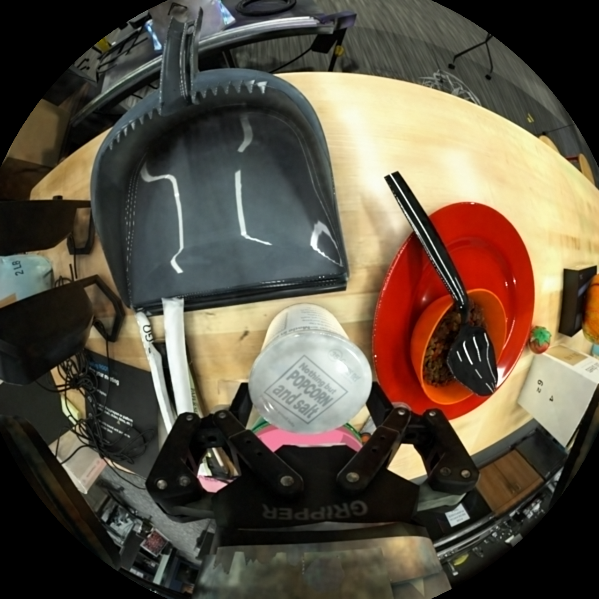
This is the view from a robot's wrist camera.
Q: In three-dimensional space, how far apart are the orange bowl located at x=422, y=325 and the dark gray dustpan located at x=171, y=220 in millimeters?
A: 256 millimetres
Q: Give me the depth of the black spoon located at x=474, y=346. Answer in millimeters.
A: 177 millimetres
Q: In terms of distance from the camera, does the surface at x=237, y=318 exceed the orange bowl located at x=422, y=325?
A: yes
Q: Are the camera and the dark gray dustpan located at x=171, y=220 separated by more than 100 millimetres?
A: yes
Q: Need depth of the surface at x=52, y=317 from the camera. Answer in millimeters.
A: 111 millimetres
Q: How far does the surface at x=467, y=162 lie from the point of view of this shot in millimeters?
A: 182 millimetres
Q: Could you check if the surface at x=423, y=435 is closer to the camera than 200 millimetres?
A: yes
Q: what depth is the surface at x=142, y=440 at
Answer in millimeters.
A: 206 millimetres
